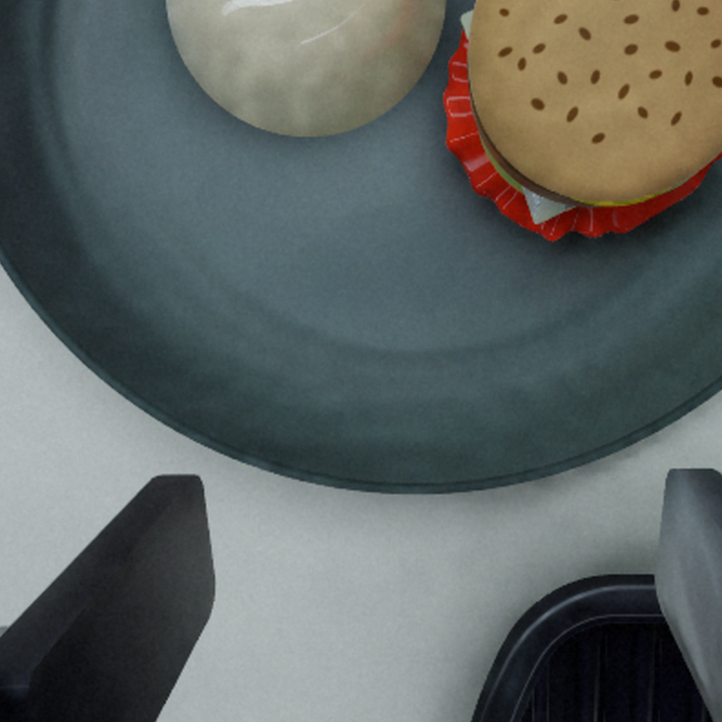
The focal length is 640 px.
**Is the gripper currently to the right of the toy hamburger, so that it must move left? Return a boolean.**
false

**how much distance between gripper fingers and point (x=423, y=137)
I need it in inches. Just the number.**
5.1

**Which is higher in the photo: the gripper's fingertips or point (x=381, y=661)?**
the gripper's fingertips

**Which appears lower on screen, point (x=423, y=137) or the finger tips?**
the finger tips

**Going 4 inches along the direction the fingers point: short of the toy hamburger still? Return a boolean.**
false

